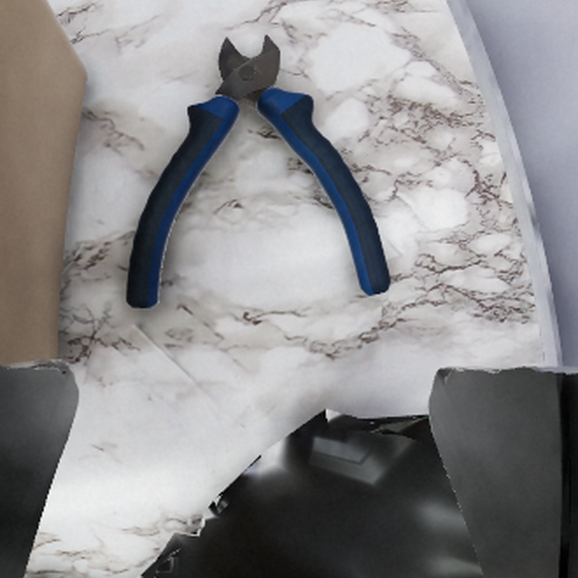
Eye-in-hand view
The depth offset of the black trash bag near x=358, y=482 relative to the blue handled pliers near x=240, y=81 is -4.8 cm.
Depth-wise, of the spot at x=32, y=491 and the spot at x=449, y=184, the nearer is the spot at x=32, y=491.
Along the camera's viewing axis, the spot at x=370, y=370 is 24.8 cm out.
